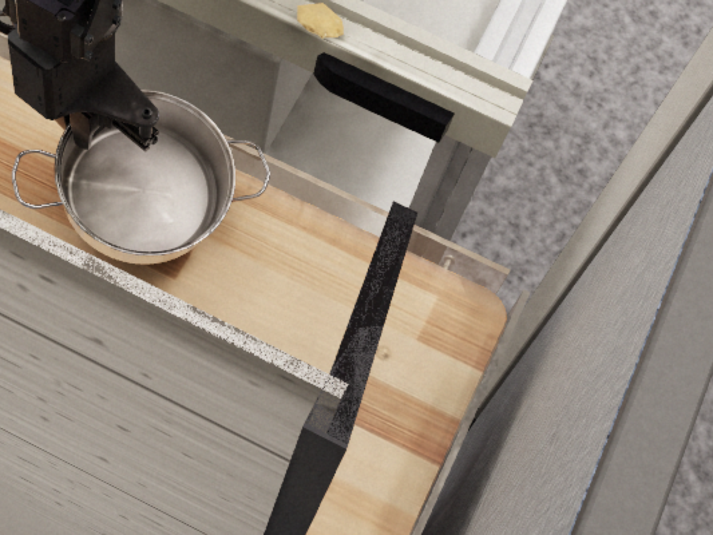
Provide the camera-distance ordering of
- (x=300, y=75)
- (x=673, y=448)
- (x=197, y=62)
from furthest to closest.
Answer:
(x=300, y=75) > (x=197, y=62) > (x=673, y=448)

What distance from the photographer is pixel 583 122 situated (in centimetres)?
147.7

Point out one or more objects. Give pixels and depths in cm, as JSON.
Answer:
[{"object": "silver metal pot", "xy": [151, 222], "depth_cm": 73.5}]

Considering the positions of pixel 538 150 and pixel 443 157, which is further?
pixel 538 150

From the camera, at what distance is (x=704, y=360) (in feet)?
1.524

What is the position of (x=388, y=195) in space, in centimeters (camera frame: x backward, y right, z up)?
(-117.5, 2.9, 6.4)

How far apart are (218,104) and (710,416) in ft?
1.973

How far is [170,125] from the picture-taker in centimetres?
75.3

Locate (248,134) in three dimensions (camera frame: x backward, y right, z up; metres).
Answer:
(-1.137, -0.093, 0.115)

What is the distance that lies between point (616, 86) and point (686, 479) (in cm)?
45.9

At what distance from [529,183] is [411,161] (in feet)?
0.898

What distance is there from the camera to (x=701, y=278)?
479mm

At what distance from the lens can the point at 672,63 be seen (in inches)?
60.33

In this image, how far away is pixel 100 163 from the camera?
739 millimetres

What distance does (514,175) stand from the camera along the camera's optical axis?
1433mm

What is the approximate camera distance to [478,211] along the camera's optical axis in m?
1.406

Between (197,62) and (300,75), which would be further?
(300,75)
